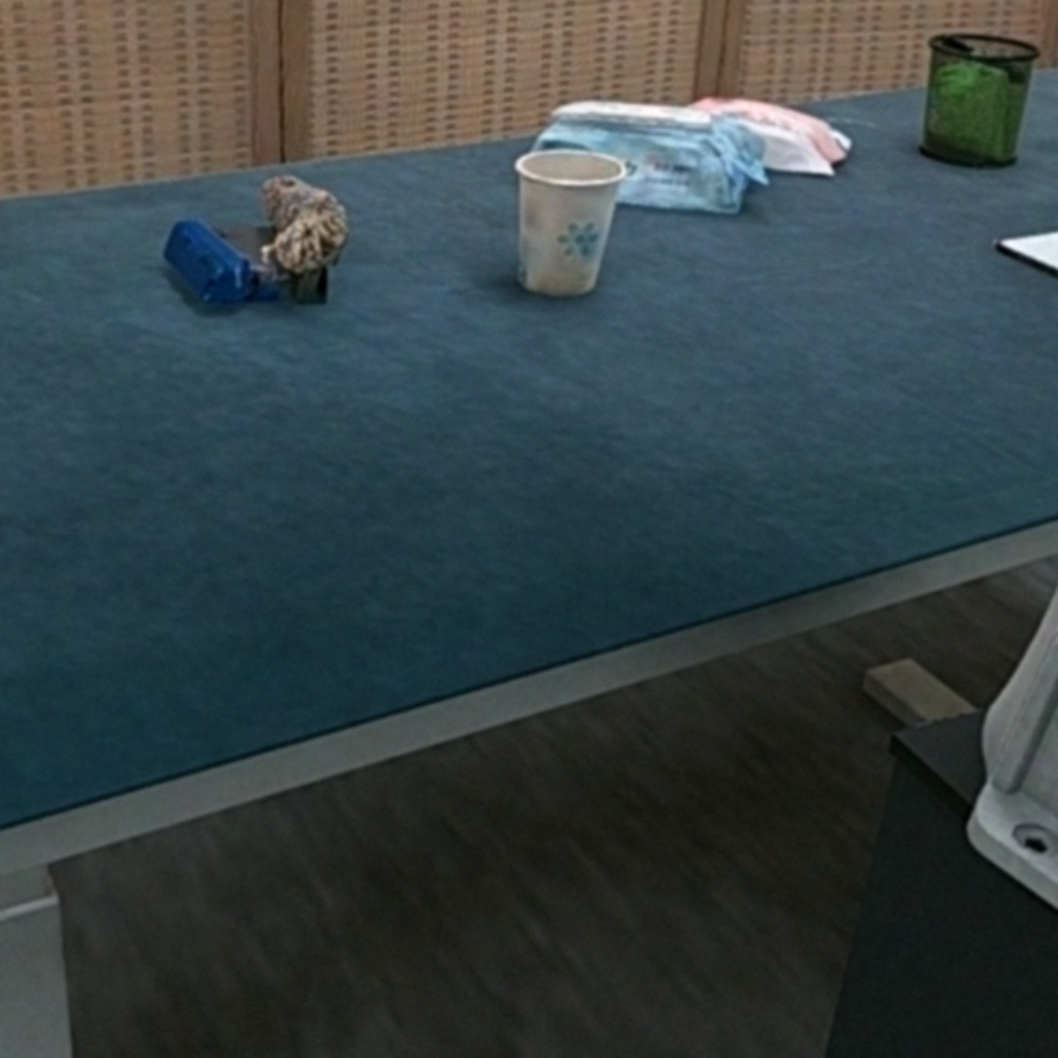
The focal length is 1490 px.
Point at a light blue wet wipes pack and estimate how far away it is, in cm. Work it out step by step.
Pixel: (656, 157)
Opposite edges: (535, 145), (761, 164)
Apparent size = sqrt((761 - 535)^2 + (164 - 145)^2) = 227 px
Real size ≈ 18.0 cm
Distance from the camera = focal length * real size / apparent size = 1490 * 18.0 / 227 = 118.1 cm
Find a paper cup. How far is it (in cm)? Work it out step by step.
Pixel: (571, 199)
Opposite edges: (570, 151), (570, 294)
Apparent size = 294 - 151 = 143 px
Real size ≈ 10.1 cm
Distance from the camera = focal length * real size / apparent size = 1490 * 10.1 / 143 = 105.2 cm
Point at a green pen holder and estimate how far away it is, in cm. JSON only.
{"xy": [970, 129], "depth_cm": 129.8}
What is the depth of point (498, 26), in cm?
163.5
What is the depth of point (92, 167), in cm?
157.5
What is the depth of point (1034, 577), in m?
2.072
